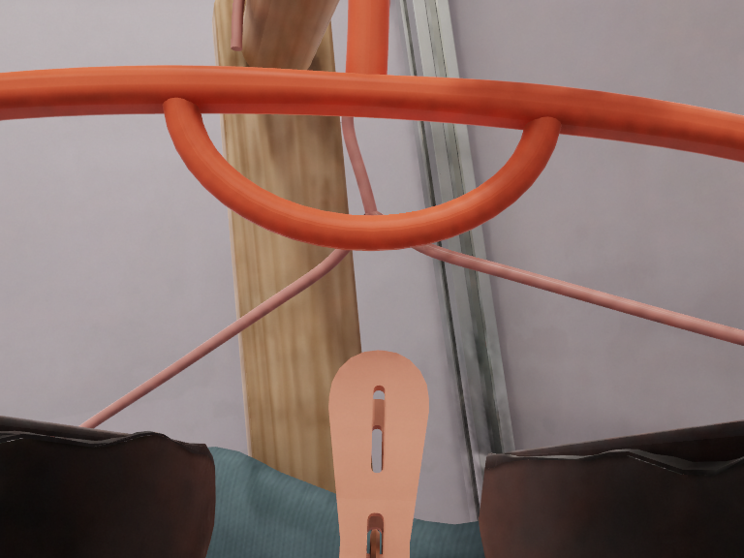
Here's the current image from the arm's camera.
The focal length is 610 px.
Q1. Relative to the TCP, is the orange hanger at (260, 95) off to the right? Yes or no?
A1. no

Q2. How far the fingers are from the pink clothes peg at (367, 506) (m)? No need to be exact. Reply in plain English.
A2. Distance from the claw tips to the pink clothes peg at (367, 506) is estimated at 0.03m.

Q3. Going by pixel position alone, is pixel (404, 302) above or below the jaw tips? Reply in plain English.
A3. In the camera image, pixel (404, 302) is above the jaw tips.

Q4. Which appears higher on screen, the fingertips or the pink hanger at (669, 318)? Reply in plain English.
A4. The pink hanger at (669, 318) is higher in the image.

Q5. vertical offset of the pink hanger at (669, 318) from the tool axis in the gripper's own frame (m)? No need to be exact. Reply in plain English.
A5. The gripper's vertical error to the pink hanger at (669, 318), expressed in its own frame, is 0.02m down.

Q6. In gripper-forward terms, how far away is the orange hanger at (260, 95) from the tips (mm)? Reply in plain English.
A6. In the pointing direction, the distance still to close between the jaws and the orange hanger at (260, 95) is 37mm.

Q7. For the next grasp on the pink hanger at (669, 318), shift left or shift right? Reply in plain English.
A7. With respect to the fingers, the pink hanger at (669, 318) is located on the right.

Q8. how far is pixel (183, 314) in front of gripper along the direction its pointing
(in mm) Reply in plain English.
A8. Only counting the approach direction, pixel (183, 314) is forward of the fingertip plane by 333mm.

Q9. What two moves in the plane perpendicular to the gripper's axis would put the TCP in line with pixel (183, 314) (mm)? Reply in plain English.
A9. To center pixel (183, 314) on the tool axis, the gripper moves 134mm to the left and 157mm down.

